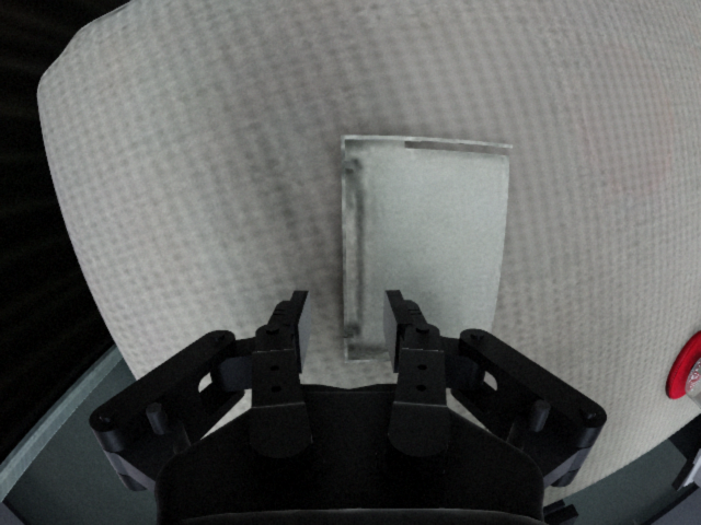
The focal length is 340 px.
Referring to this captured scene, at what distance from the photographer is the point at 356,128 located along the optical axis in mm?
183

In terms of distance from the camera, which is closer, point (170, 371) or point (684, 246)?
point (170, 371)

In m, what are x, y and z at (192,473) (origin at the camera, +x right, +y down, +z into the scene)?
(-0.032, 0.043, 0.054)

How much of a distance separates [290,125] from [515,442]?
0.600 ft

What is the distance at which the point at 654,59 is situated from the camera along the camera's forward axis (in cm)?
16.0

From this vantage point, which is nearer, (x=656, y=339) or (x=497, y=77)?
(x=497, y=77)

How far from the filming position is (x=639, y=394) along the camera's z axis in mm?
257

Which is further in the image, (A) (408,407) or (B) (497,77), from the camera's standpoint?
(B) (497,77)

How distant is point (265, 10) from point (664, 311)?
1.351ft

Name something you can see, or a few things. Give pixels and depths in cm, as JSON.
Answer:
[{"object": "rectangular slab", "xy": [408, 226], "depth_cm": 19.8}]

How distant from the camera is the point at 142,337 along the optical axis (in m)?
0.22

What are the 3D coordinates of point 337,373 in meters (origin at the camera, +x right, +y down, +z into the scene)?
(-0.009, 0.078, 0.230)

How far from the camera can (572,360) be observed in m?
0.23

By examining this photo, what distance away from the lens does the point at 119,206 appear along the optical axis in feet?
0.63

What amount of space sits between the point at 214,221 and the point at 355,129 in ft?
0.33

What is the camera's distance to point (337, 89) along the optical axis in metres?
0.17

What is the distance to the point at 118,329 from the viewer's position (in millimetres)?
220

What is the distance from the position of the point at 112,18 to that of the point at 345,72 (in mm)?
176
